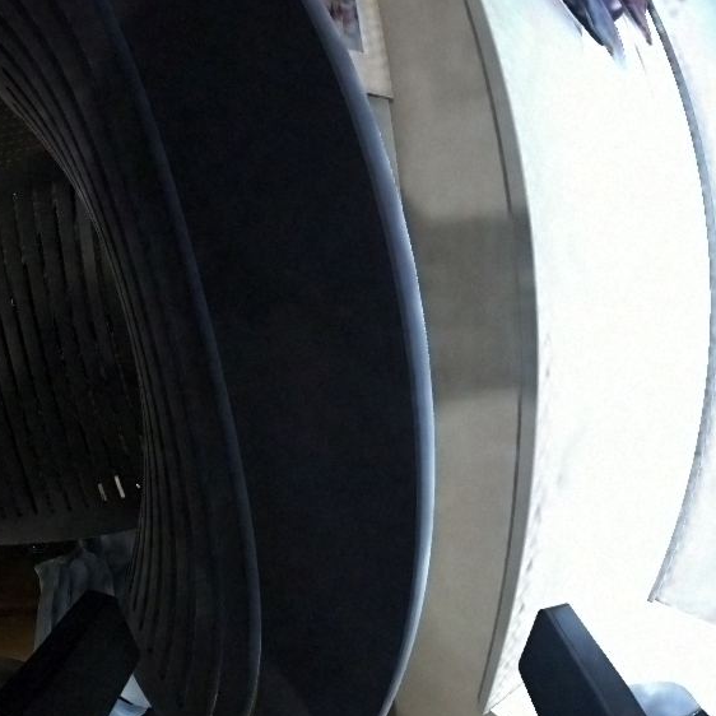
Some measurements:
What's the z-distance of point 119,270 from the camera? 15.0 centimeters
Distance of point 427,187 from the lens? 37.7 centimeters
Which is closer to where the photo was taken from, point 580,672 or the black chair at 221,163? point 580,672
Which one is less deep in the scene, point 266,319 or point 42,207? point 266,319
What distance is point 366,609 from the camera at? 7.8 centimeters
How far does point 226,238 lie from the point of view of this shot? 7.8 centimeters
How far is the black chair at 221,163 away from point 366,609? 10.6 centimeters
